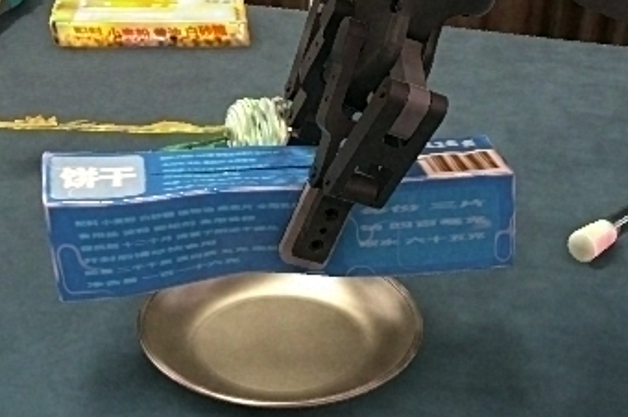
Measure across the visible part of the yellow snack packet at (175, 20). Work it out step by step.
True size: about 14.8 cm
Endpoints: (49, 20), (245, 20)
Size in pixels = 245 - 49 = 196 px
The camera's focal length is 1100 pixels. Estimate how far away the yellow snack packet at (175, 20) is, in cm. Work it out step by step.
Distance from the camera = focal length * true size / size in pixels = 1100 * 14.8 / 196 = 83.1 cm
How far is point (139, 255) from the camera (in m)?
0.46
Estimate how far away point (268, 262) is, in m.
0.49
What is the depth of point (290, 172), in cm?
47.9
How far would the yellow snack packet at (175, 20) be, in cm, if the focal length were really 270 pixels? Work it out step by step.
Distance from the camera = focal length * true size / size in pixels = 270 * 14.8 / 196 = 20.4 cm
